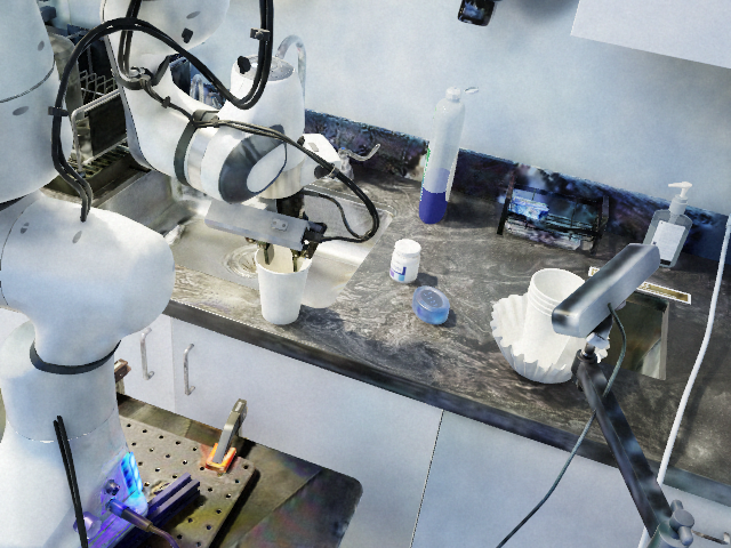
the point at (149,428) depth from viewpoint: 1.01 m
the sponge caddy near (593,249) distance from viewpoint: 1.41 m
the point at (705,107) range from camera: 1.34 m
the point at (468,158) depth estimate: 1.53 m
